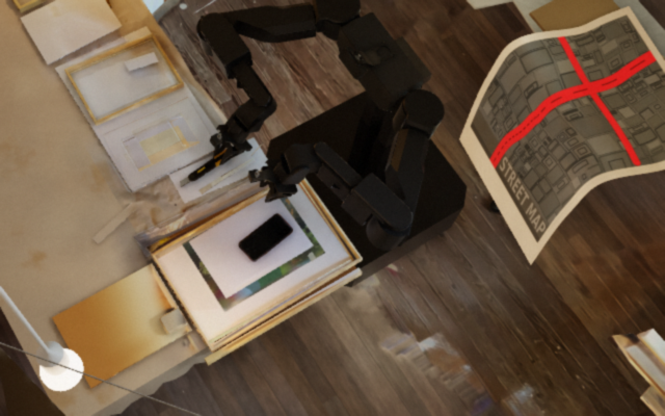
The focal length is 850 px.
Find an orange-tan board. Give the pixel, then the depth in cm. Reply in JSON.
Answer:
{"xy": [108, 348], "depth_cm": 222.8}

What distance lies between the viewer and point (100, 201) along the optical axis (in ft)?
7.88

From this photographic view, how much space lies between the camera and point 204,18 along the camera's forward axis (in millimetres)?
2411

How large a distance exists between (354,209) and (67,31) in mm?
1106

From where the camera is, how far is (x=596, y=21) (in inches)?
122.37

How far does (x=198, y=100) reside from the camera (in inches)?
101.19

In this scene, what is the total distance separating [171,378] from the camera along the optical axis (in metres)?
2.33

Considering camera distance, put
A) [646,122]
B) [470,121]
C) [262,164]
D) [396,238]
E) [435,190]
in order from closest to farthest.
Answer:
[396,238]
[262,164]
[646,122]
[435,190]
[470,121]

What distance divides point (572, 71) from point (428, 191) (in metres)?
0.67

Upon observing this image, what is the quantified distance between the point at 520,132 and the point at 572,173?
0.28m

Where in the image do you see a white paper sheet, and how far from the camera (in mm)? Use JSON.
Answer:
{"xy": [214, 251], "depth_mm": 2360}

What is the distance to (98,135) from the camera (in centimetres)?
247.7

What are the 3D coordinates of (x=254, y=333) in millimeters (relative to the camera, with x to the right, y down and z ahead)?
(-210, 335, 2271)

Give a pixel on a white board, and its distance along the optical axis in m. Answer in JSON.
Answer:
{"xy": [187, 195], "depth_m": 2.439}

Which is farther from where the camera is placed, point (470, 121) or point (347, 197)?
point (470, 121)

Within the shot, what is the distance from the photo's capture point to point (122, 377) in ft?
7.26

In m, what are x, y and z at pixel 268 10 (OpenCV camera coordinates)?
(-0.184, -0.567, 2.442)

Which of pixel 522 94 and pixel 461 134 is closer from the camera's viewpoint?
pixel 522 94

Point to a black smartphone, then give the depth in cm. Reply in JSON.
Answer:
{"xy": [276, 230], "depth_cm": 239.3}

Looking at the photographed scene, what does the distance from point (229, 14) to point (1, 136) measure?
746mm

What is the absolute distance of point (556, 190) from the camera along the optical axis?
3.02 meters

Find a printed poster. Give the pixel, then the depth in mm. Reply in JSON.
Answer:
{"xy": [570, 126], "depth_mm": 2927}
